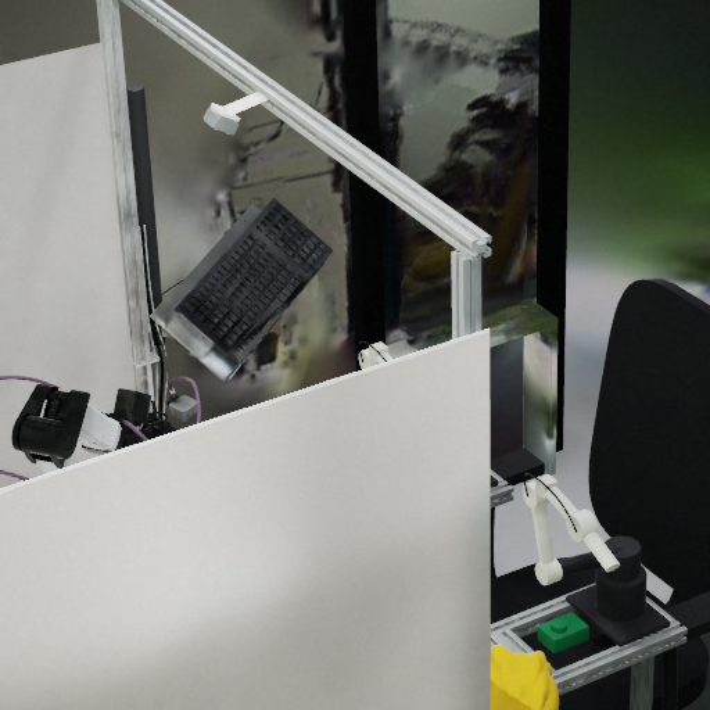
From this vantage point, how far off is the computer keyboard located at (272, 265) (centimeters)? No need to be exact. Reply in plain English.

About 428 cm.

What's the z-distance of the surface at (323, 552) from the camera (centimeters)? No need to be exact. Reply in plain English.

I'd say 302 cm.

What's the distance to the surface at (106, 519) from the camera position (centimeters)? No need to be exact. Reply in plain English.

About 280 cm from the camera.

